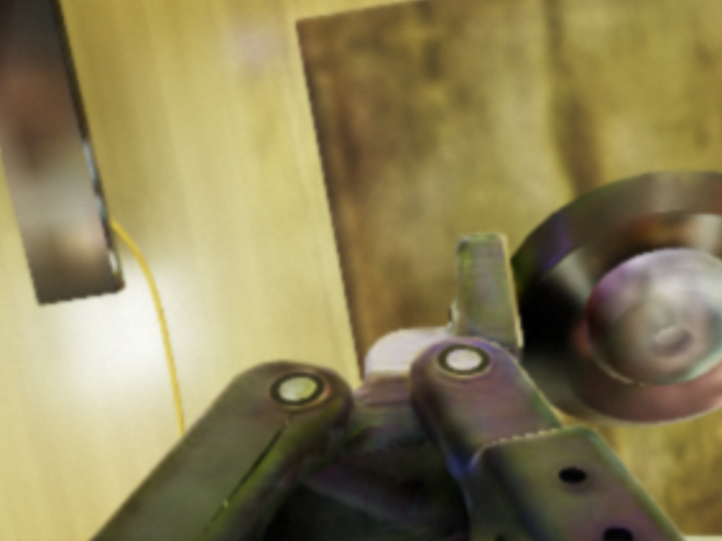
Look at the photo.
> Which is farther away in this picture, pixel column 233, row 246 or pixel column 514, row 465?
pixel column 233, row 246
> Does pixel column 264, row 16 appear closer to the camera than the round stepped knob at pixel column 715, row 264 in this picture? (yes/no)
no
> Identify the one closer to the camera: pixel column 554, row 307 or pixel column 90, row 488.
pixel column 554, row 307
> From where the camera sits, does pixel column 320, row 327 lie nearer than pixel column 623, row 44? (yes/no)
no
